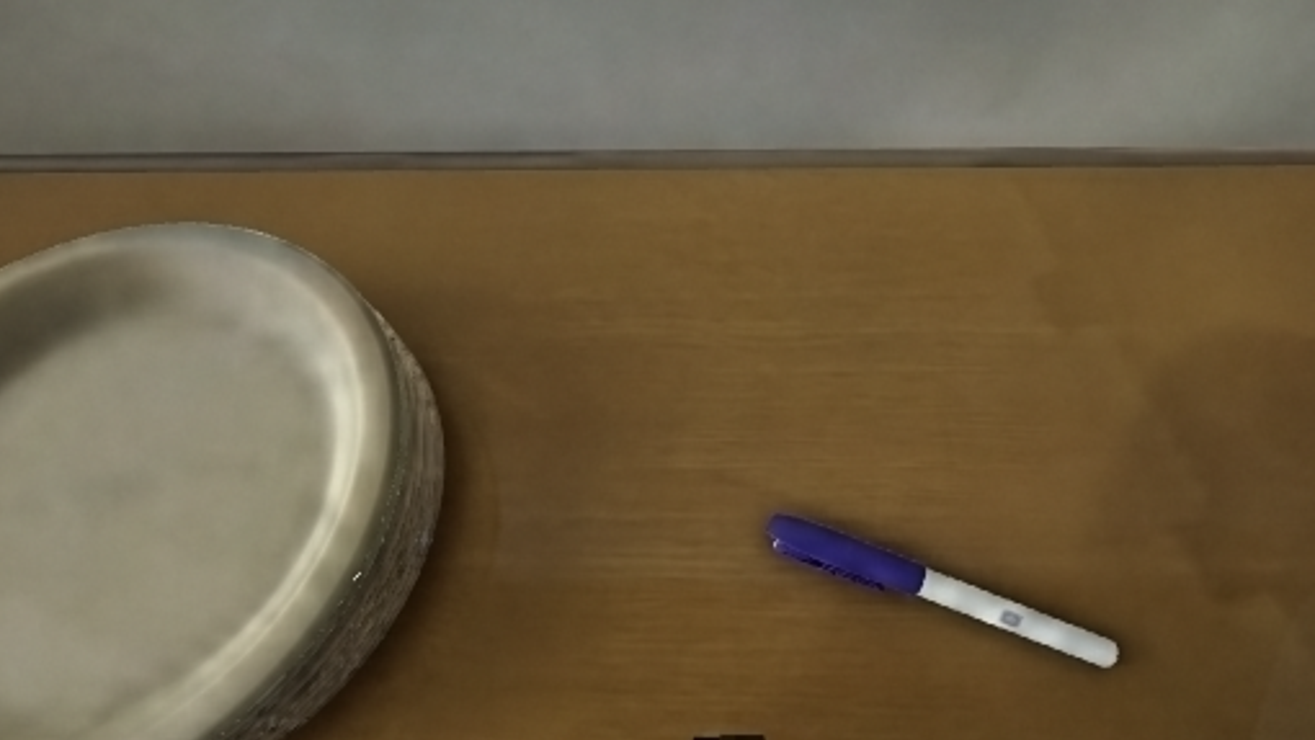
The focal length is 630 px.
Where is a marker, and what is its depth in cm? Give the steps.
Position in the image: (1048, 625)
Edge pixels: (923, 582), (1116, 657)
Size in the image = sqrt((1116 - 923)**2 + (657 - 582)**2) = 207 px
True size ~ 7.4 cm
Distance = focal length * true size / size in the image = 630 * 7.4 / 207 = 22.5 cm
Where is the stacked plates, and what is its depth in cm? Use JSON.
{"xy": [344, 661], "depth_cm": 22.3}
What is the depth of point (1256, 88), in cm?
34.7
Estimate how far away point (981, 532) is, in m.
0.265
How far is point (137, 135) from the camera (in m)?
0.381
